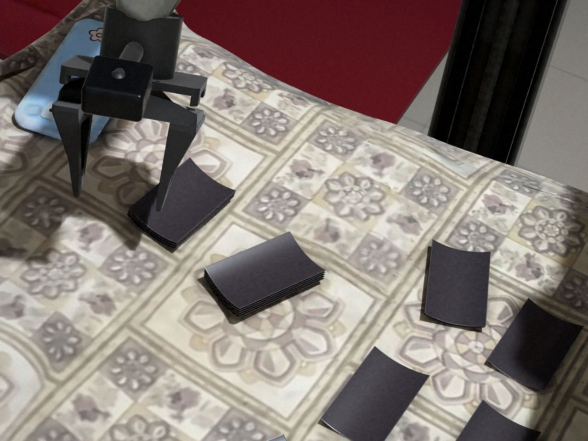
The dark curved sheet at (x=453, y=279) is at a depth of 109.0 centimetres.
The dark rectangular sheet at (x=358, y=407) is at a depth of 99.5 centimetres.
Seen from the camera, the spot at (x=376, y=83) lies at a depth of 241.7 centimetres.
The distance of the spot at (x=584, y=399) from the dark rectangular sheet at (x=358, y=407) is about 17.4 centimetres.
The camera sees the spot at (x=463, y=324) at a depth of 105.8 centimetres.
